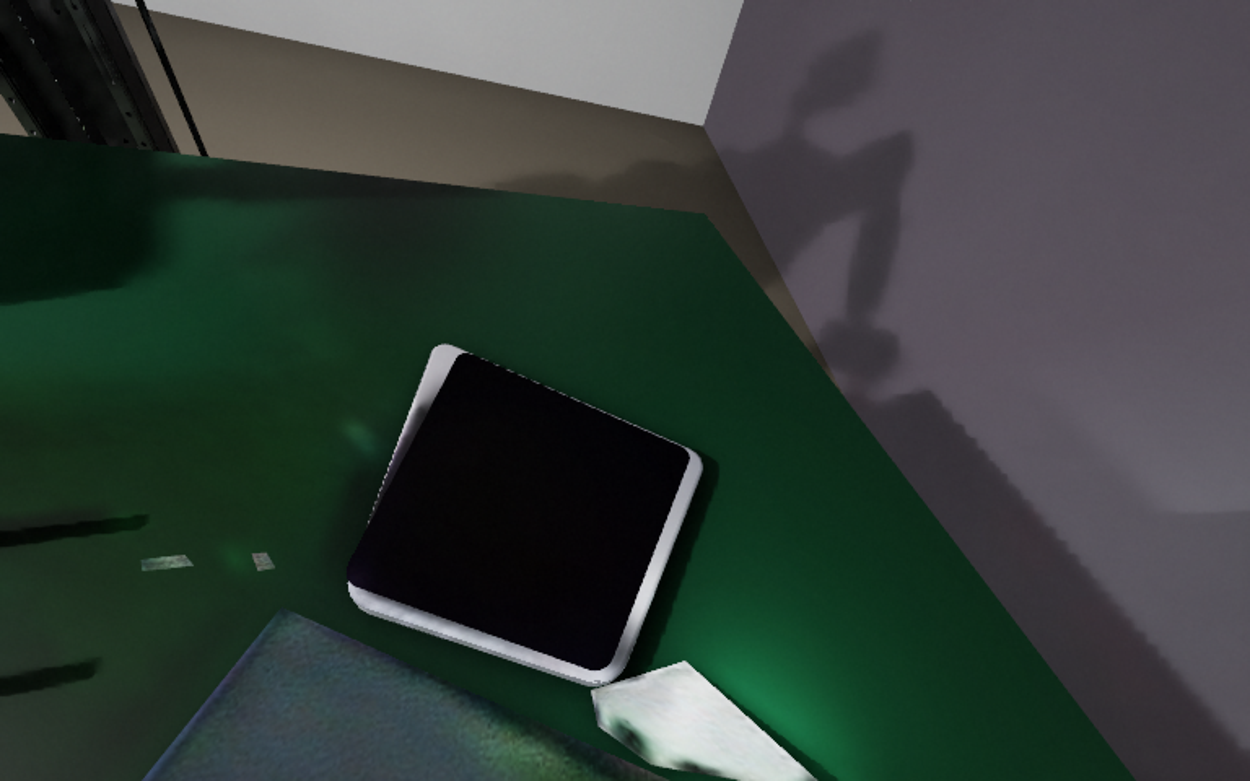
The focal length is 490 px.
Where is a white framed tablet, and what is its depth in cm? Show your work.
Position in the image: (541, 485)
Edge pixels: (387, 470), (660, 578)
Apparent size = √((660 - 387)² + (578 - 470)²) = 294 px
Actual size ≈ 13.2 cm
Depth = focal length × actual size / apparent size = 490 × 13.2 / 294 = 22.0 cm
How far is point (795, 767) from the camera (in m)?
0.184
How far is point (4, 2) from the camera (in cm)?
58.6
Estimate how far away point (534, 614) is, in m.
0.196
